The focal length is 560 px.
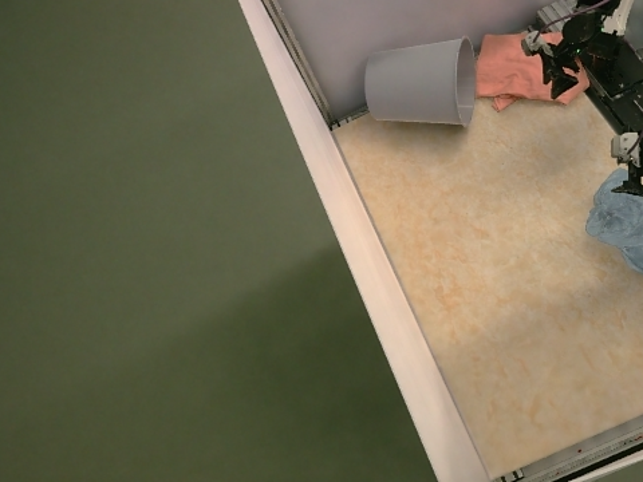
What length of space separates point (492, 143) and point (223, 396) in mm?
1516

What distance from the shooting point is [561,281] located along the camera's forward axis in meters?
1.387

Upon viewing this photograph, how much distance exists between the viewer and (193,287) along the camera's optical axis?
265.0 cm

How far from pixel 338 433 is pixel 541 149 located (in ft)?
4.275

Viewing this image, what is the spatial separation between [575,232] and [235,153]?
1882mm

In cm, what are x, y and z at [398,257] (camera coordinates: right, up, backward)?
(21.4, -4.6, -155.6)

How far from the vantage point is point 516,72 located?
5.370ft

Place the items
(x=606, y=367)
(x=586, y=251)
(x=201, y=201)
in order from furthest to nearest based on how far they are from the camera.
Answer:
(x=201, y=201)
(x=586, y=251)
(x=606, y=367)

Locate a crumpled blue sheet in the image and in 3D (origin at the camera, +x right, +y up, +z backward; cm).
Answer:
(624, 224), at (73.6, 4.1, -132.0)

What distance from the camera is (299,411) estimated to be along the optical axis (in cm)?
225.6

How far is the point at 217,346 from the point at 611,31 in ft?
6.228

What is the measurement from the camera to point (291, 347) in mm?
2376

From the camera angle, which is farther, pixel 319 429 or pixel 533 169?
pixel 319 429

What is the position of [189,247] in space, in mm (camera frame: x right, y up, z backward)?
(-629, -29, -2749)

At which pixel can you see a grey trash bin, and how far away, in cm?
(417, 83), 152.5 cm

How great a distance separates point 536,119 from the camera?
158.9 centimetres

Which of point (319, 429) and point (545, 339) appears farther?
point (319, 429)

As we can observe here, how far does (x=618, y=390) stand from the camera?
125.1 cm

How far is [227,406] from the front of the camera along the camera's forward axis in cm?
236.3
